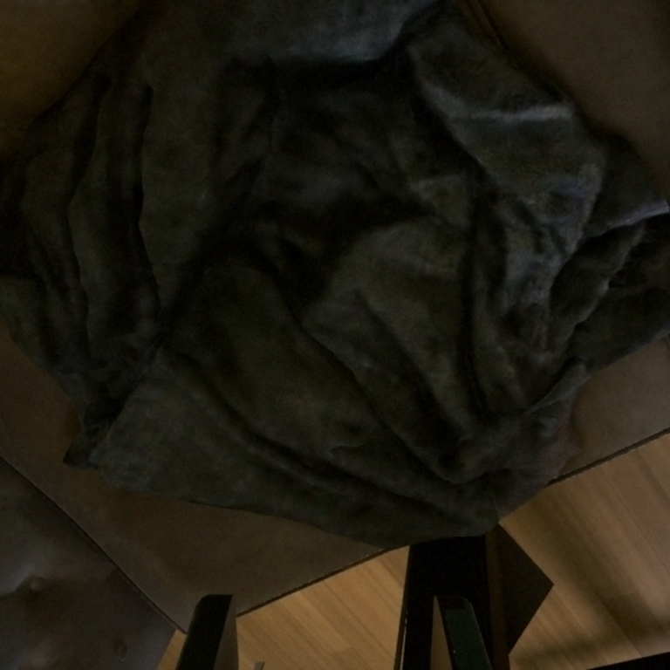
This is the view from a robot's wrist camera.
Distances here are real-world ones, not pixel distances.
the spot at column 373, row 93 distance from the spot at column 665, row 493 - 1078 mm.
the spot at column 387, row 45/the spot at column 308, row 298 closer to camera - The spot at column 387, row 45.
camera-to-spot at column 655, row 556 distance - 1195 mm.
camera-to-spot at column 373, row 93 distance - 454 mm.
the spot at column 665, row 493 distance to camera - 1121 mm.
distance from camera to the spot at column 240, row 639 - 1612 mm.
the spot at column 654, row 650 observed depth - 1316 mm.
